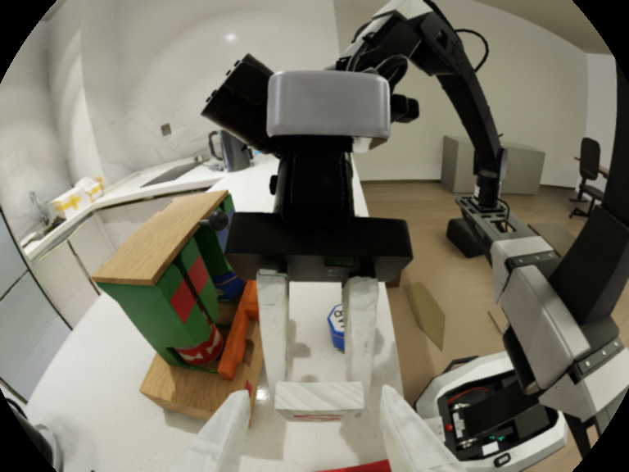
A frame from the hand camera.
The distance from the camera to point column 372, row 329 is 4.8 in.
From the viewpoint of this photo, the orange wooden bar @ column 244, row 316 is 10.1 in away.
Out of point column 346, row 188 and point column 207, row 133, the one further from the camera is point column 207, row 133.
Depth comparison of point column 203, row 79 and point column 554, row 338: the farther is point column 203, row 79.
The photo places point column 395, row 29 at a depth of 6.8 in.
